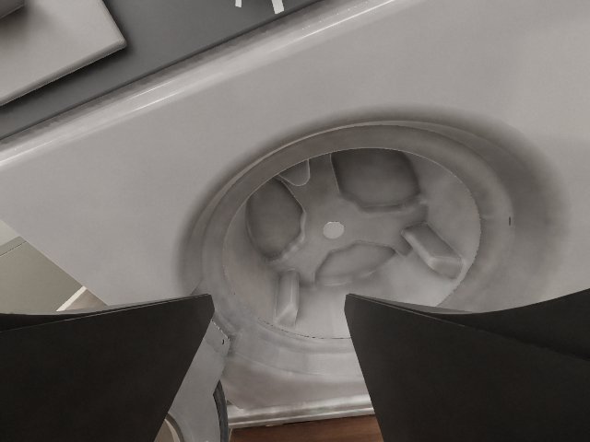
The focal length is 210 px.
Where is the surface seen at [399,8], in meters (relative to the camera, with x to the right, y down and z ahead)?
(0.036, -0.073, 0.071)

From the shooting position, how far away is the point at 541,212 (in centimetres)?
12.3

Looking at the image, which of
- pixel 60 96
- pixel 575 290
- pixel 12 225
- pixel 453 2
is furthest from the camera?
pixel 575 290

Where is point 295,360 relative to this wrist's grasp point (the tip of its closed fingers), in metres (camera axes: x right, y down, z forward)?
(0.009, 0.115, 0.126)

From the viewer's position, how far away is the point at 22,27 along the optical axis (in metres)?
0.081

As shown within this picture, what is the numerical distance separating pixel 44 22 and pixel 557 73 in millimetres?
199

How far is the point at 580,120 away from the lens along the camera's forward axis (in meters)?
0.089

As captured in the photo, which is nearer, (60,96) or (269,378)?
(60,96)

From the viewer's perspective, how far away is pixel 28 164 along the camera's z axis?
0.326ft

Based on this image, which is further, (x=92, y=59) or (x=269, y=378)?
(x=269, y=378)

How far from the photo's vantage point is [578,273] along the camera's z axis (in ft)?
0.454

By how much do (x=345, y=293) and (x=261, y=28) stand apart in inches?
11.35

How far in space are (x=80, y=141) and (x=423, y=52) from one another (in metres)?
0.148

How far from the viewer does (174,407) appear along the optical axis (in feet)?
0.467

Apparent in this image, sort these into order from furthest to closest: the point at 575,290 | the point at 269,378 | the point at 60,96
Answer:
the point at 269,378, the point at 575,290, the point at 60,96

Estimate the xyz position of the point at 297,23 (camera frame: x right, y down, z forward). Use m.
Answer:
(0.001, -0.082, 0.086)

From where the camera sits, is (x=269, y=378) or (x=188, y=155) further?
(x=269, y=378)

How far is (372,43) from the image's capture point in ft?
0.249

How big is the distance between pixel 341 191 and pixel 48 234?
0.758 ft

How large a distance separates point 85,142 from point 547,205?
239mm

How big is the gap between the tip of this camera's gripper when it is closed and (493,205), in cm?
15.5

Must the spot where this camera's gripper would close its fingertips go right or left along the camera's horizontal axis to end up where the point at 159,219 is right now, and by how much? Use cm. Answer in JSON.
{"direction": "left", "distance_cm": 6.7}

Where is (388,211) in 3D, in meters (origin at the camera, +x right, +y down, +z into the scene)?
(0.107, -0.011, 0.238)

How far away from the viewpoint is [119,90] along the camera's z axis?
0.322 feet

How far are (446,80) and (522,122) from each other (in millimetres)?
41

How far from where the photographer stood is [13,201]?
110 mm

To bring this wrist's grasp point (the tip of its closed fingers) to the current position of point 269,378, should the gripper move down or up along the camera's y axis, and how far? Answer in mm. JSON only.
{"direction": "down", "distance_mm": 129}
